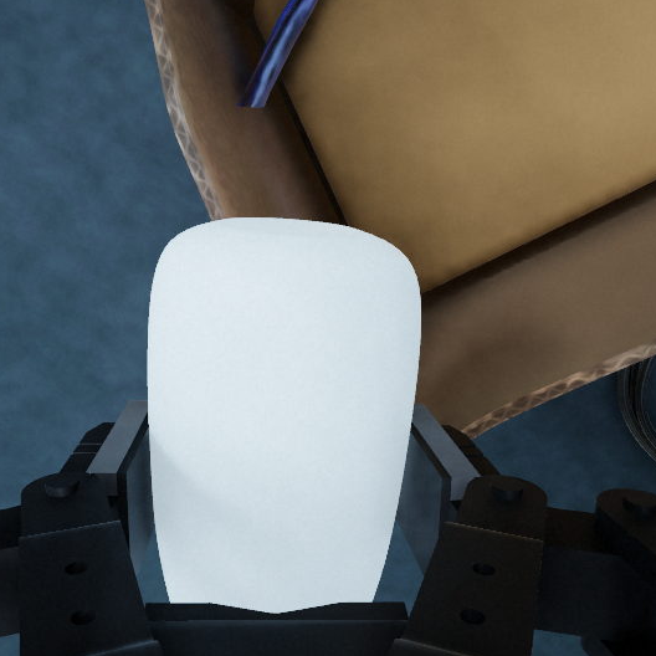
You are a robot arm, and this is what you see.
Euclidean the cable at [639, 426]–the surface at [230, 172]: 240mm
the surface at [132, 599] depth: 75mm
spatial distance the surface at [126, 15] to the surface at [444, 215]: 168mm
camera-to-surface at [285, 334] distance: 115mm
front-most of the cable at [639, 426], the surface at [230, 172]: the surface at [230, 172]
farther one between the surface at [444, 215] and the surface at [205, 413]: the surface at [444, 215]
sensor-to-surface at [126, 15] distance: 306mm
